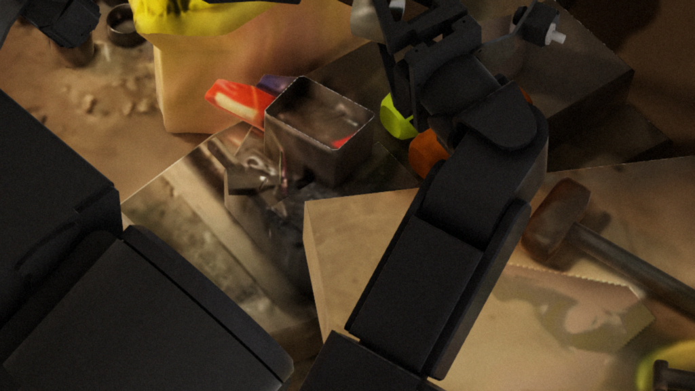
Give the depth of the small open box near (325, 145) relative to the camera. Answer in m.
1.90 m.
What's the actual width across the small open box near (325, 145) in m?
0.14 m.
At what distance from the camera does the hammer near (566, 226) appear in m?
1.60 m.
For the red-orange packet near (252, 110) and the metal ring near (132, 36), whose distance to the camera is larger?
The metal ring.
